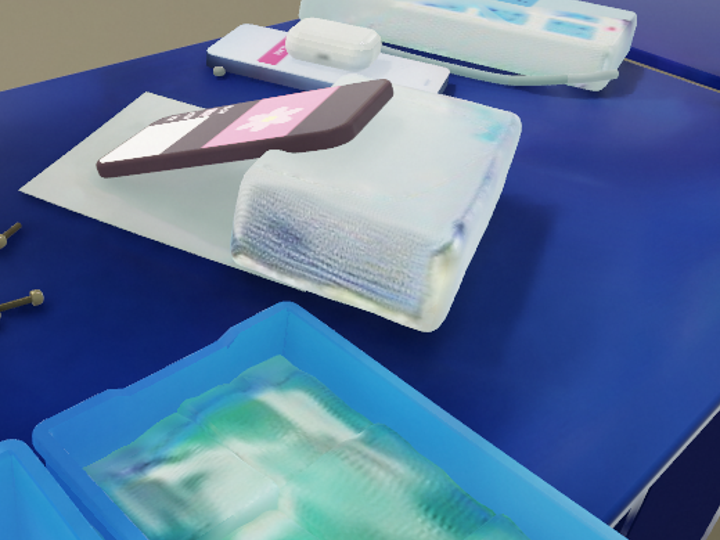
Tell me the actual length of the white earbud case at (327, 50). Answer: 60 millimeters
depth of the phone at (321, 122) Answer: 365 millimeters
